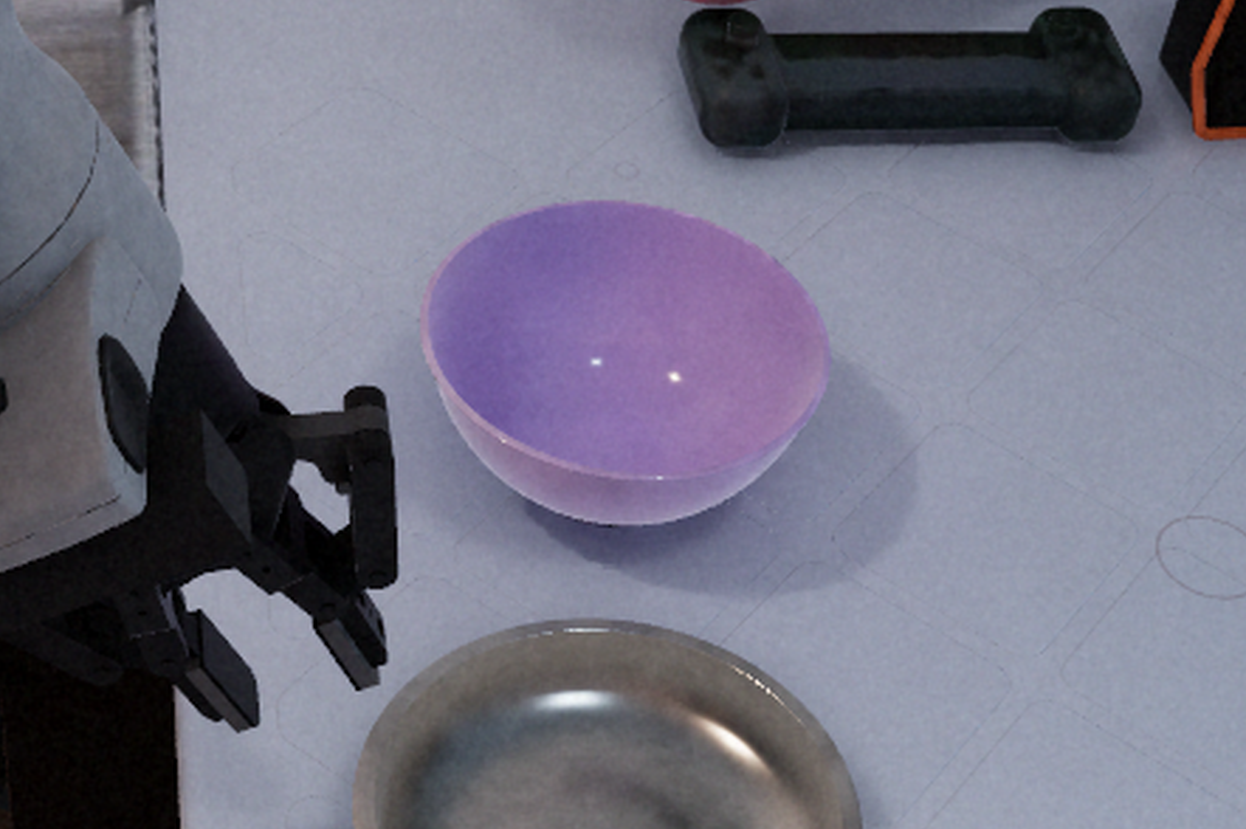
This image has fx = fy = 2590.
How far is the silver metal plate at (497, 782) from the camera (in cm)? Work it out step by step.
Actual size ≈ 16.8 cm
Edge pixels: (352, 821), (862, 821)
Size in pixels = 862 - 352 = 510 px
Distance from the camera = focal length · actual size / size in pixels = 2590 · 16.8 / 510 = 85.3 cm
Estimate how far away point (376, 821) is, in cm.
83.1
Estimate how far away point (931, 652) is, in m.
0.961
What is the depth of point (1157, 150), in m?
1.200
